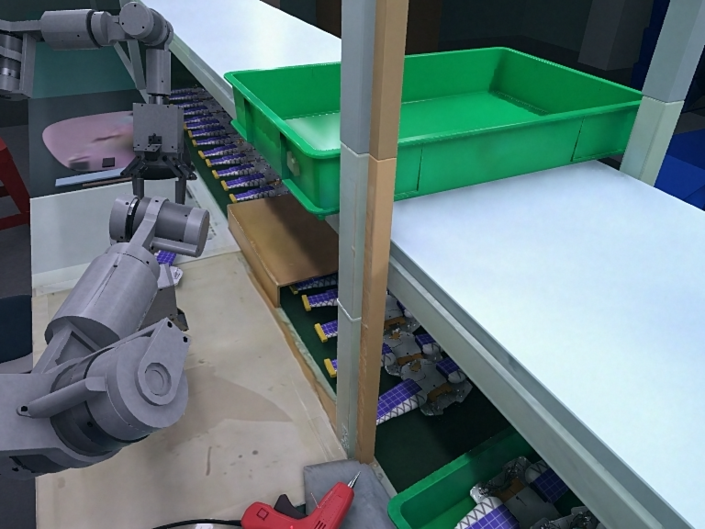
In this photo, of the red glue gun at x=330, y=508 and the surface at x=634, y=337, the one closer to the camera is the surface at x=634, y=337.
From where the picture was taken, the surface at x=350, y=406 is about 735 millimeters away.
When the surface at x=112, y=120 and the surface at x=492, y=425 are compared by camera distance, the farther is the surface at x=112, y=120.
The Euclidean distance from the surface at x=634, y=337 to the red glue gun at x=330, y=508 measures 423 millimeters.
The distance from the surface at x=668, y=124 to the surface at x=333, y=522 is 676 millimeters.
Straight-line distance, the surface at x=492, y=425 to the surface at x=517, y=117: 528 millimeters.
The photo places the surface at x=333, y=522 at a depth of 679 millimeters.
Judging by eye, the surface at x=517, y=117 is 966 millimeters from the camera.
